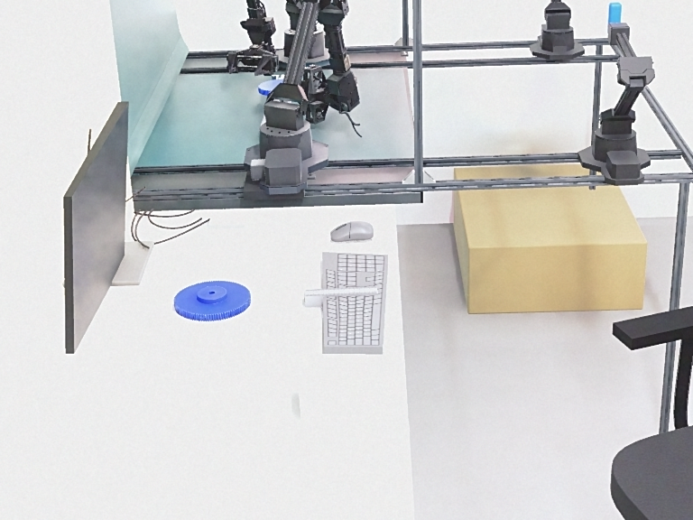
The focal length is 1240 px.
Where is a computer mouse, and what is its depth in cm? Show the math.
Position in the image: (348, 235)
Endpoints: (330, 232), (373, 229)
Span in the image = √((373 - 330)² + (232 - 229)²) = 43 px
Actual span ≈ 9.6 cm
Depth = focal length × actual span / span in the image = 1240 × 9.6 / 43 = 276.8 cm
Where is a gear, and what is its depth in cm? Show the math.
Position in the image: (224, 299)
Endpoints: (174, 305), (250, 296)
Span in the image = √((250 - 174)² + (305 - 296)²) = 77 px
Actual span ≈ 15.1 cm
Depth = focal length × actual span / span in the image = 1240 × 15.1 / 77 = 243.2 cm
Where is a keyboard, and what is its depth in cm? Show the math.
Position in the image: (353, 336)
Endpoints: (323, 303), (385, 303)
Span in the image = 385 - 323 = 62 px
Actual span ≈ 12.2 cm
Depth = focal length × actual span / span in the image = 1240 × 12.2 / 62 = 244.0 cm
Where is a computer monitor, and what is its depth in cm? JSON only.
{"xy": [98, 264], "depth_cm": 237.4}
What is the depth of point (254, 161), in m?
2.906
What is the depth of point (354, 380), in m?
2.054
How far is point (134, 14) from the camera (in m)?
3.269
